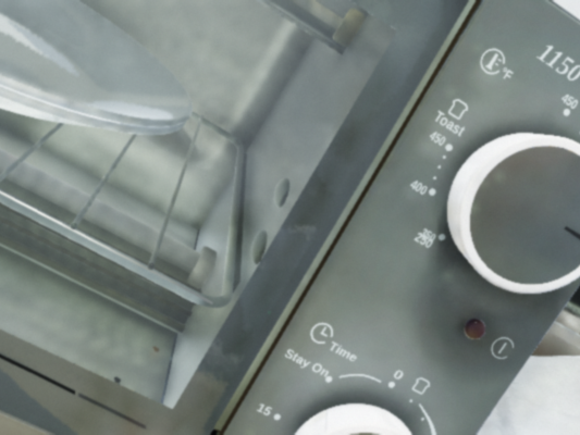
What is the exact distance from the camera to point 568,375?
0.257 m

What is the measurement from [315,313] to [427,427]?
51mm

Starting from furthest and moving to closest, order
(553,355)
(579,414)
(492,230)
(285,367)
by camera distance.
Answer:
(553,355) → (579,414) → (285,367) → (492,230)

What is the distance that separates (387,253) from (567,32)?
0.076 metres

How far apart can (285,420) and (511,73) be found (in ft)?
0.381

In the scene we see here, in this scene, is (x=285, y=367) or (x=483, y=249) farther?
(x=285, y=367)

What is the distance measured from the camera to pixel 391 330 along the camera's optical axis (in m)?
0.203

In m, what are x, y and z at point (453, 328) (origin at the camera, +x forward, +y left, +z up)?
(0.205, -0.047, -0.032)

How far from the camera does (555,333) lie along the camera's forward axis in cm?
160.7

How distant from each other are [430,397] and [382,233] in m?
0.053

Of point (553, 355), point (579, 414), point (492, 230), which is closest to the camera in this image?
point (492, 230)

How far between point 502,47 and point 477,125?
0.070 feet

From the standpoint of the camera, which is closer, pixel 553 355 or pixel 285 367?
pixel 285 367

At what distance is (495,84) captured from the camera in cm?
19.0

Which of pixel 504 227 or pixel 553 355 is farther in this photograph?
pixel 553 355

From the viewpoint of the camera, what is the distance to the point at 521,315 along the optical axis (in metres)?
0.207

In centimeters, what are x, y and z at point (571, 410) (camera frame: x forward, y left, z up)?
(25.7, -10.2, -7.0)

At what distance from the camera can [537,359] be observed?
26.7cm

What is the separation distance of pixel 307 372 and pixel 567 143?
9.4 centimetres

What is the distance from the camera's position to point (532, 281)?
185 mm

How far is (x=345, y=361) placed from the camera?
0.204 metres

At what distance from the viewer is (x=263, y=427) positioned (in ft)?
0.678

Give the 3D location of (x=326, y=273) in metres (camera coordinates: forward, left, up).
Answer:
(0.197, -0.010, -0.016)
